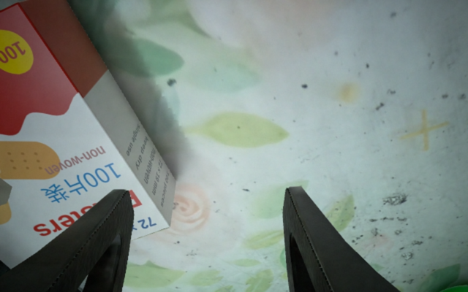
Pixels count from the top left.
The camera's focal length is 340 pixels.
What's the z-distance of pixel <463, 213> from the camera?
about 0.271 meters
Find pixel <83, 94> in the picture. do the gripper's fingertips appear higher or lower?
lower
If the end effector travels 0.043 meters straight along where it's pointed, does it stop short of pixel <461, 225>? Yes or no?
yes
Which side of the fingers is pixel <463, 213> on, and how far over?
right by 0.191 meters
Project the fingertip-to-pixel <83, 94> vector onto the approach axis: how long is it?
about 0.060 meters
